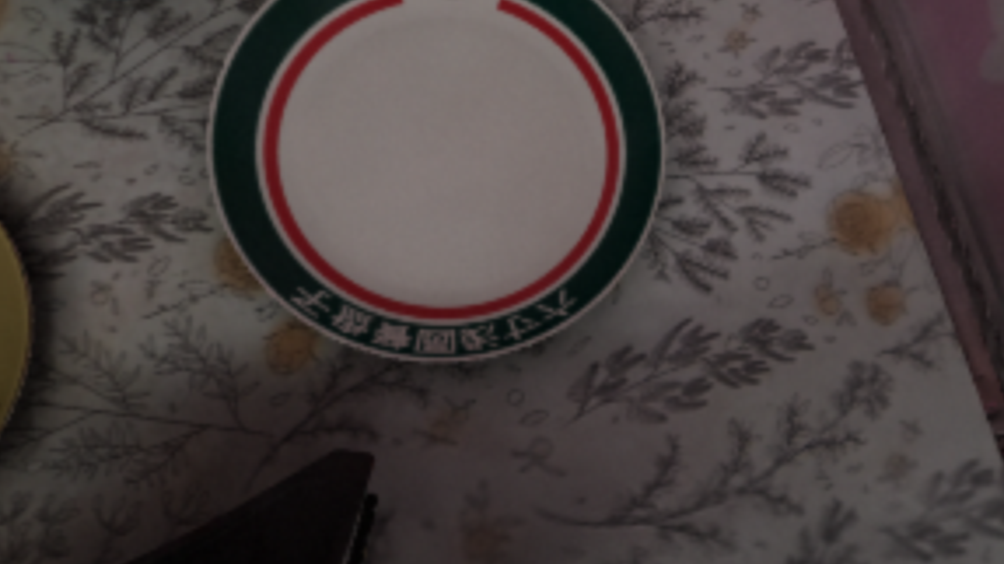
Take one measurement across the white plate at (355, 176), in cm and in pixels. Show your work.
Real size: about 18.2 cm
Edges: (207, 147), (663, 147)
Size in pixels = 663 - 207 = 456 px
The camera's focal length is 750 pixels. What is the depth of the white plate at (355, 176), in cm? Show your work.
Depth = focal length * real size / size in pixels = 750 * 18.2 / 456 = 29.9 cm
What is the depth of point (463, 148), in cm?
31.8
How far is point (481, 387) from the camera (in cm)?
30.3
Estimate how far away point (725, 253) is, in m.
0.33
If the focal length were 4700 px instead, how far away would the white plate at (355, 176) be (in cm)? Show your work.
Depth = focal length * real size / size in pixels = 4700 * 18.2 / 456 = 187.6 cm
